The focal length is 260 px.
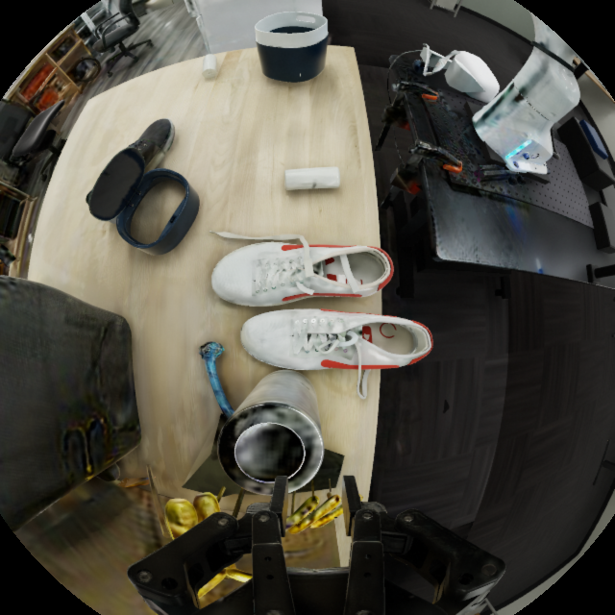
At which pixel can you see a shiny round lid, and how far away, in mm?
(261, 453), 190 mm

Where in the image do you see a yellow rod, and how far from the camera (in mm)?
[334,503], 224 mm

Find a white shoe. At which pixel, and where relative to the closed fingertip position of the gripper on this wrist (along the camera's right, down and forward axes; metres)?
(240, 281), offset (-0.089, -0.145, 0.185)

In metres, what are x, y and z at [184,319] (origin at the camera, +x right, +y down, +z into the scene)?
(-0.184, 0.018, 0.353)

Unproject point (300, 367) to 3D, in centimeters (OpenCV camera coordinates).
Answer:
(-0.9, 7.7, 32.2)

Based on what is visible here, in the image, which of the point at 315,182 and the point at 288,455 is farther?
the point at 315,182

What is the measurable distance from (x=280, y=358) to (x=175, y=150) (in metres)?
0.423

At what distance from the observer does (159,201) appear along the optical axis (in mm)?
365

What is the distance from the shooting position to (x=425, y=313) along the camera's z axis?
3.979ft

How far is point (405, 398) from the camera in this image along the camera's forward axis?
1187 millimetres

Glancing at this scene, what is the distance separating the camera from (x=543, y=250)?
0.383 metres

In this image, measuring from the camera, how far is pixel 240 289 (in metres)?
0.315

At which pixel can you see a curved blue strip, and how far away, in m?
[208,355], 0.329 m

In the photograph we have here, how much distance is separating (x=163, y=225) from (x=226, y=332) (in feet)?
0.694

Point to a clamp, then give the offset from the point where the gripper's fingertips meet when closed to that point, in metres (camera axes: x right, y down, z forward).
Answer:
[418, 150], offset (0.193, -0.390, 0.232)

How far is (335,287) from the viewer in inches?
11.55

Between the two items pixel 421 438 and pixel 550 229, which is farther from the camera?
pixel 421 438

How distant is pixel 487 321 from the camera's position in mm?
1209

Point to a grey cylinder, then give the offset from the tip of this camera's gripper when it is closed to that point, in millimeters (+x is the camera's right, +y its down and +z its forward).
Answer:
[282,388], offset (-28, -32, 108)

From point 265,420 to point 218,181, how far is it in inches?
14.34

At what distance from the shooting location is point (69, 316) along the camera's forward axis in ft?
0.734

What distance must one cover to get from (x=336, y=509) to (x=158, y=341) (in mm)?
344

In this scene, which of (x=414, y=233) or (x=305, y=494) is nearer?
(x=305, y=494)
